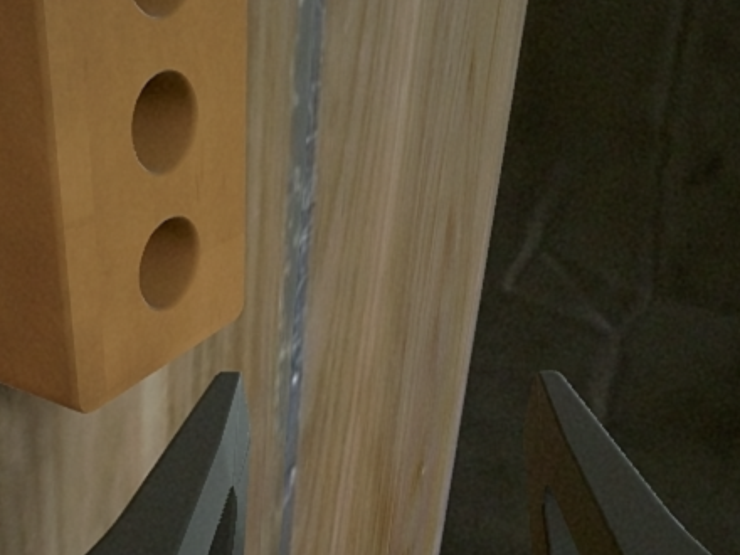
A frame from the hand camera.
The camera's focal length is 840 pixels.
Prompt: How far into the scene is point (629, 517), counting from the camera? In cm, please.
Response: 8.4 cm

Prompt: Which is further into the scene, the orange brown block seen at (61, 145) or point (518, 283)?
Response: Point (518, 283)

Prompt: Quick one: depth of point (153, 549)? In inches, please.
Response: 3.1 in

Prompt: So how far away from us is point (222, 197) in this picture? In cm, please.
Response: 17.9 cm

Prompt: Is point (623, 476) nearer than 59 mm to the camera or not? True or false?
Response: False

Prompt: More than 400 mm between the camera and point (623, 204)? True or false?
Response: True

